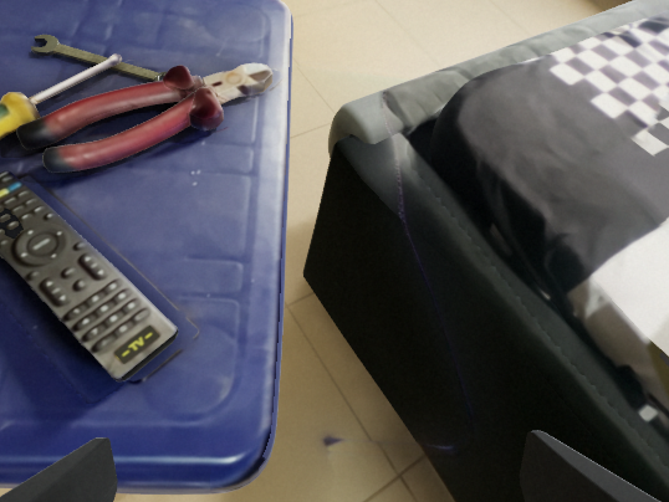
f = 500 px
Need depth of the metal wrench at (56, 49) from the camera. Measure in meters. around 0.399 m
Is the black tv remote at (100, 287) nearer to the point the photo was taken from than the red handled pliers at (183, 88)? yes
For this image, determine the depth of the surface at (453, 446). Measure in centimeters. around 82.1 cm
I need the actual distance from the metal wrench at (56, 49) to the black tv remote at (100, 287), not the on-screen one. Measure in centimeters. around 23.1 cm
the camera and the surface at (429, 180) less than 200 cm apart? yes
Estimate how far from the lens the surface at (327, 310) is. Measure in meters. around 1.036 m
